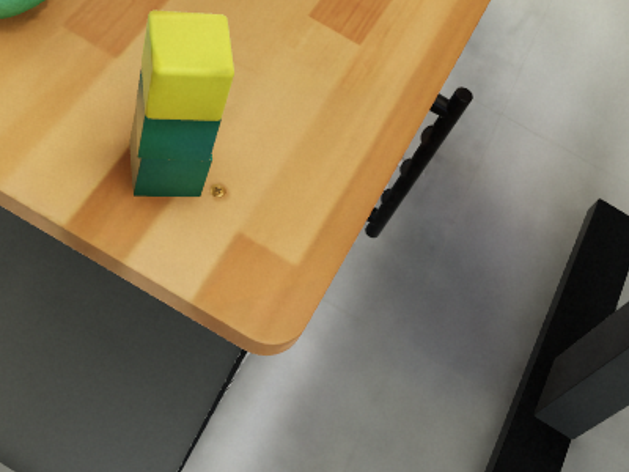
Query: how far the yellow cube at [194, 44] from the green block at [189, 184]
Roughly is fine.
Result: Going straight from the yellow cube at [194, 44] to the green block at [189, 184] covers 0.08 meters.
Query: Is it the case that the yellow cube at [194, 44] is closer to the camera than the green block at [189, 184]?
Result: Yes
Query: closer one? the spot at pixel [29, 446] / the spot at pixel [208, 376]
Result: The spot at pixel [29, 446] and the spot at pixel [208, 376] differ in depth, and the closer of them is the spot at pixel [208, 376].
